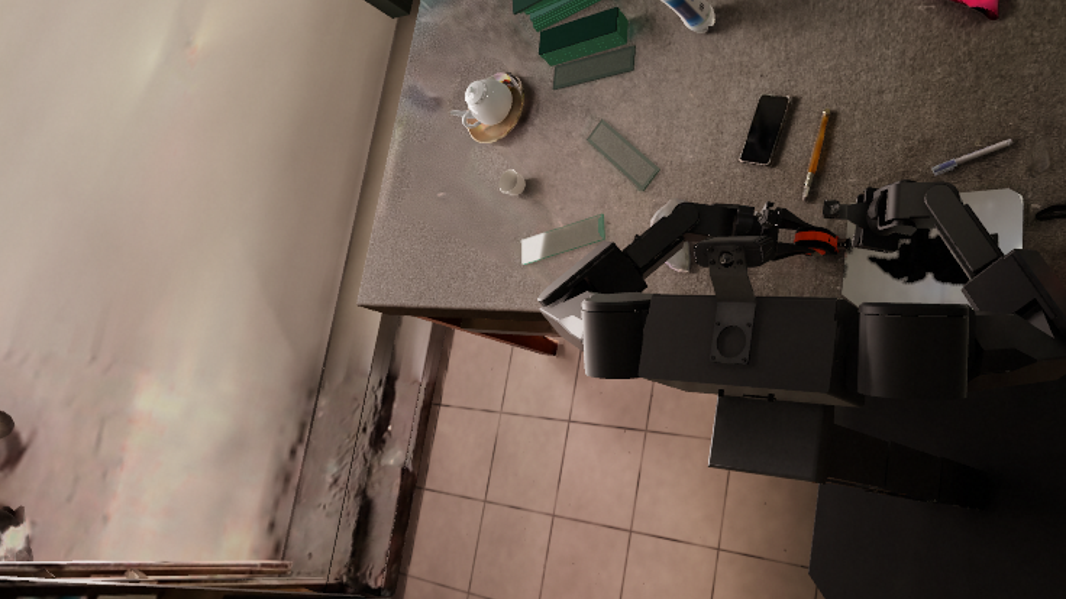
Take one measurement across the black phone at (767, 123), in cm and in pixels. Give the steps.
True span ≈ 14.7 cm
Edge pixels: (754, 164), (777, 95)
Span in the image = √((777 − 754)² + (164 − 95)²) = 73 px
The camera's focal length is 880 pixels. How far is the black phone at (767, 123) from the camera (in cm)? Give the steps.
Distance from the camera = focal length × true span / span in the image = 880 × 14.7 / 73 = 177.2 cm
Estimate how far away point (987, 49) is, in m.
1.551
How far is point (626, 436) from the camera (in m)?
2.700
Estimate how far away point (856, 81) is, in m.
1.677
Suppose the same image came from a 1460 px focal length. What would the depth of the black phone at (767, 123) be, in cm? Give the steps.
Distance from the camera = focal length × true span / span in the image = 1460 × 14.7 / 73 = 294.0 cm
